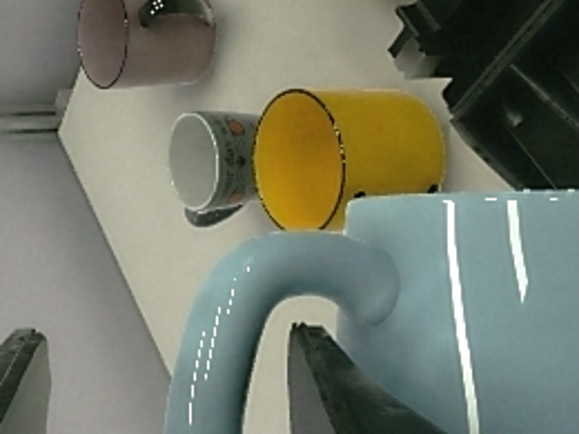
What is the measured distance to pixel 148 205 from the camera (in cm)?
92.2

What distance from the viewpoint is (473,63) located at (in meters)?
0.250

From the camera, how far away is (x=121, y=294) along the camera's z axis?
3.309 feet

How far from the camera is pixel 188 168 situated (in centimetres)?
71.7

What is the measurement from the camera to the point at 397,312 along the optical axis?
19.2cm

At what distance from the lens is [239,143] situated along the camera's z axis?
66.7cm

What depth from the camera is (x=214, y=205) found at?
2.220 ft

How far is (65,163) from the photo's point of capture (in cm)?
110.4

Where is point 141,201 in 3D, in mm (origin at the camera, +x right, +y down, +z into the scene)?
(-142, -15, 932)
